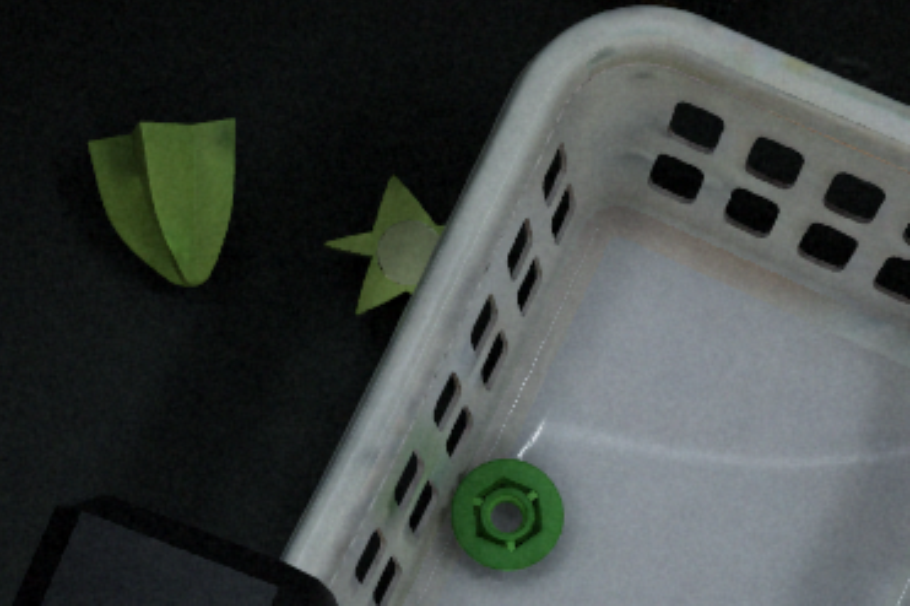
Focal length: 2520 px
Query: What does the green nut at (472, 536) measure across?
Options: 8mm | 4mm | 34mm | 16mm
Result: 34mm
